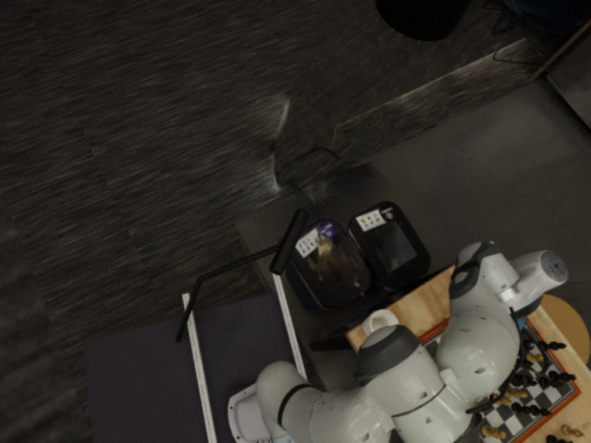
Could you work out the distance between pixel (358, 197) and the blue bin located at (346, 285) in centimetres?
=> 88 cm
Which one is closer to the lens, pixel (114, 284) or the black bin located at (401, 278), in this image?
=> the black bin located at (401, 278)
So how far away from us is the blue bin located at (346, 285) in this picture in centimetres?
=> 163 cm
